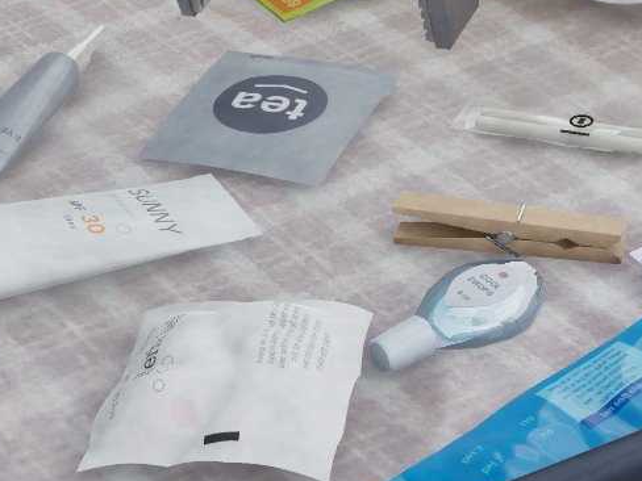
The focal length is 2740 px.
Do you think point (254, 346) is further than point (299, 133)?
No

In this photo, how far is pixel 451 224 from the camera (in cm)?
85.4

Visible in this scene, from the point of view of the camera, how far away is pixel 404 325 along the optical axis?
0.80 meters

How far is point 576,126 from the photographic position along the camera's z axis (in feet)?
2.97

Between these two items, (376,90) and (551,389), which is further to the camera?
(376,90)

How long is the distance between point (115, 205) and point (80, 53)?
0.347 feet

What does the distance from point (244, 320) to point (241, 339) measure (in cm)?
1.0

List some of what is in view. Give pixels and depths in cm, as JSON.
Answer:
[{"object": "blue eye drop bottle", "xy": [492, 309], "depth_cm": 80.9}, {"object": "wooden clothes peg", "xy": [562, 228], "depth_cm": 84.4}, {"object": "white packet", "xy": [287, 406], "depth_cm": 76.2}, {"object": "grey tea sachet", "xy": [242, 128], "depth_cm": 92.0}]

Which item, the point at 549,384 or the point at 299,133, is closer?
the point at 549,384

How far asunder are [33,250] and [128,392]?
94 millimetres

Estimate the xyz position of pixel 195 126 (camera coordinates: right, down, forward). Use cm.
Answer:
(-4.2, -3.8, 92.4)

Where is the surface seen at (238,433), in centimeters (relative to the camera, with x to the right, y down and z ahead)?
(-2.3, 5.3, 75.5)

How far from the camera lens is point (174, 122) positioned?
931 mm

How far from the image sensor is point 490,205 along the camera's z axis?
85.6 cm

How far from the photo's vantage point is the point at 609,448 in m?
0.69

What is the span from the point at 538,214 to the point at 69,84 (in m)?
0.19

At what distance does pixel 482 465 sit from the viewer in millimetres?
749

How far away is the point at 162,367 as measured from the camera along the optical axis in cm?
77.1
